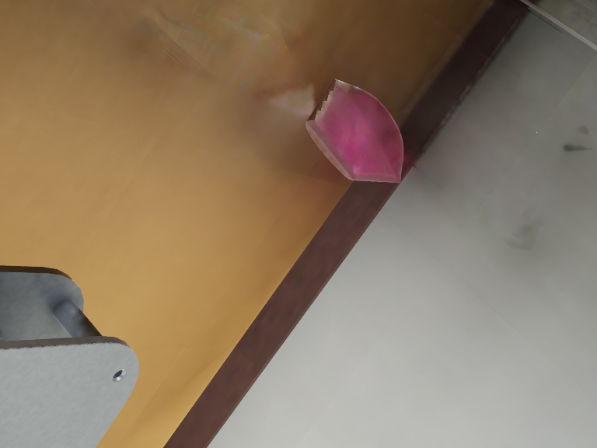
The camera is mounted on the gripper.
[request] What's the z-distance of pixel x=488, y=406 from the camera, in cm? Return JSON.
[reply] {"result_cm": 144.2}
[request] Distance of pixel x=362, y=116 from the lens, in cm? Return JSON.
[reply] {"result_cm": 111.3}
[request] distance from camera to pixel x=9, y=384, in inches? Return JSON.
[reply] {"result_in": 25.0}
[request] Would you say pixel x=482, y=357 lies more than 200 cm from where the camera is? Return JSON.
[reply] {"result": false}
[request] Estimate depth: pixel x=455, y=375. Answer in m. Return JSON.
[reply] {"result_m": 1.475}
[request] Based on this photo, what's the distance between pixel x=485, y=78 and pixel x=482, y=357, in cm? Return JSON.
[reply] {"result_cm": 45.9}
